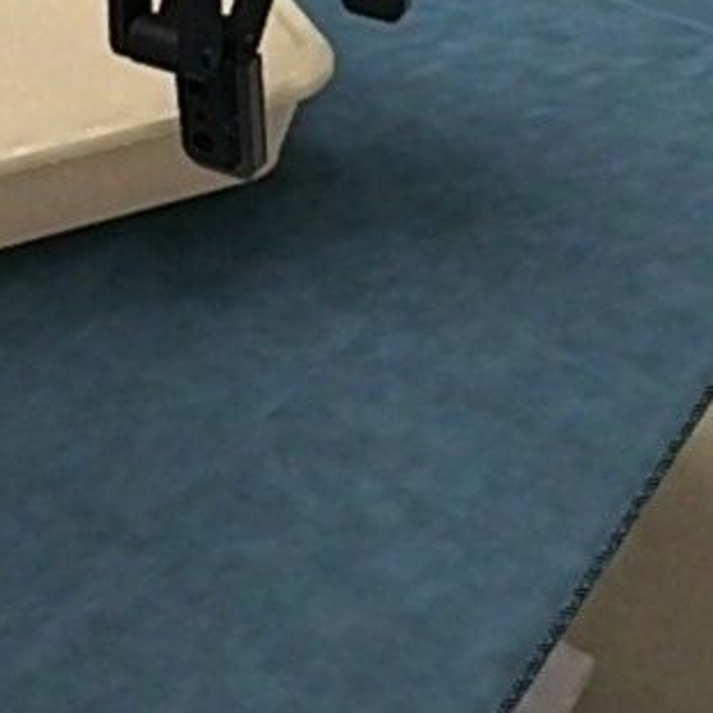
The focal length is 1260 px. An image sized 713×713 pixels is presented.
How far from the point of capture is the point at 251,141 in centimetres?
32.7

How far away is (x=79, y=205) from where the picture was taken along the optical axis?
14.88 inches

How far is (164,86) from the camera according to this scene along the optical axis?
1.224ft

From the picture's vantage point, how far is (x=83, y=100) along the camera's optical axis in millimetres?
368

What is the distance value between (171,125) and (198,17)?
7.9cm

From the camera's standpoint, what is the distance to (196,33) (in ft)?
0.918

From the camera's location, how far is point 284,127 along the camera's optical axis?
0.392 meters

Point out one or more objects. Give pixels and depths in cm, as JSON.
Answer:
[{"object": "beige plastic container", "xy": [155, 180], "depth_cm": 38.3}]

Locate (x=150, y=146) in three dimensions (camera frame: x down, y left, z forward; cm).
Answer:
(-6.2, 6.1, 36.8)

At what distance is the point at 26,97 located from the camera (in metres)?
0.368

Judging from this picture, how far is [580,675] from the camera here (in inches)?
43.24

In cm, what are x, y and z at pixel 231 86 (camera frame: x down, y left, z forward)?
(-6.8, 3.2, 31.4)
